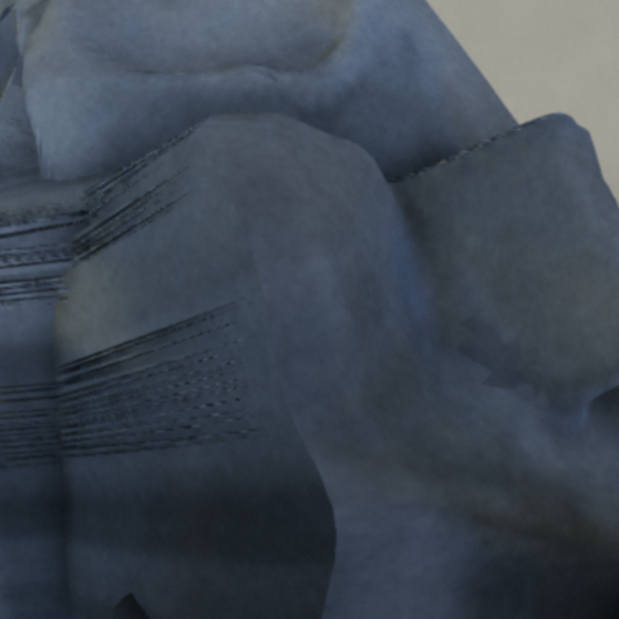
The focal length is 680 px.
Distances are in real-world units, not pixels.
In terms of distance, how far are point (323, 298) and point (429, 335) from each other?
0.106 feet

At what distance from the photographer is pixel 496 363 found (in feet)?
0.337

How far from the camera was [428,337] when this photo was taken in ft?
0.343

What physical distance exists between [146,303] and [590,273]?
6.5cm

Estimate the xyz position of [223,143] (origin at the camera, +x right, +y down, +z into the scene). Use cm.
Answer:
(-1.1, -2.1, 8.2)

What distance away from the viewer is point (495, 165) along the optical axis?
111 mm

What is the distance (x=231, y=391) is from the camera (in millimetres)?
81

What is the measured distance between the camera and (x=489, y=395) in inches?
3.78

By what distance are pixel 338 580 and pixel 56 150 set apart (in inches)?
3.69

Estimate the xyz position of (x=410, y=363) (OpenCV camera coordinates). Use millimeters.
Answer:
(14, 8, 93)

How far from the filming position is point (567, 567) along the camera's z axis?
0.265ft

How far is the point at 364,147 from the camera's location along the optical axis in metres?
0.131

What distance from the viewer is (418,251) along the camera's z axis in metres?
0.114

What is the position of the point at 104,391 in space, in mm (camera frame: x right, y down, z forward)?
(-32, 13, 103)

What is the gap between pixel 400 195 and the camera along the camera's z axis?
0.123m
